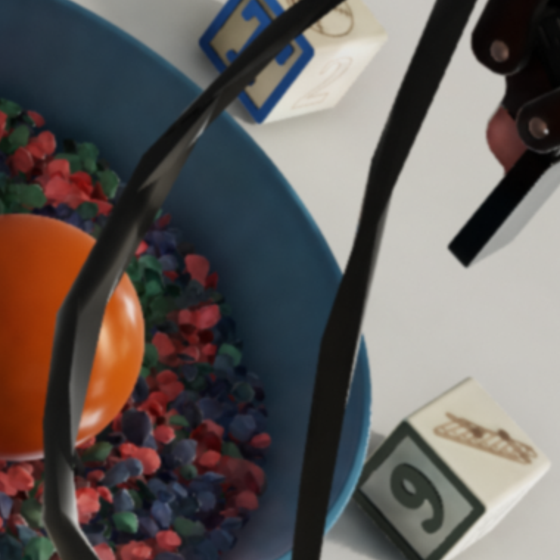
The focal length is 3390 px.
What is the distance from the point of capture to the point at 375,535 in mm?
816

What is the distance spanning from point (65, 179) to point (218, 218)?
0.121 ft

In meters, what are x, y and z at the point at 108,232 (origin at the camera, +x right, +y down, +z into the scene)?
(-0.029, -0.008, 0.573)

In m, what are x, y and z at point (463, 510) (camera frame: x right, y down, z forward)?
(0.043, 0.055, 0.802)

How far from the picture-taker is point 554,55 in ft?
2.50

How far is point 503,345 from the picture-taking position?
2.917 feet

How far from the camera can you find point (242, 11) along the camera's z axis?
88.9cm

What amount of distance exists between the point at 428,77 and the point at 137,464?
0.17m

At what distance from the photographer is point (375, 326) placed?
0.87m

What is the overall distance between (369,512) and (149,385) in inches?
3.66

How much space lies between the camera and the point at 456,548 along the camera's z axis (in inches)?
31.95

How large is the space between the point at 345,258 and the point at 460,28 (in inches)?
12.16

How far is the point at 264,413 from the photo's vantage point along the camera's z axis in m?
0.76

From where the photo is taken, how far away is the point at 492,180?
0.93 metres
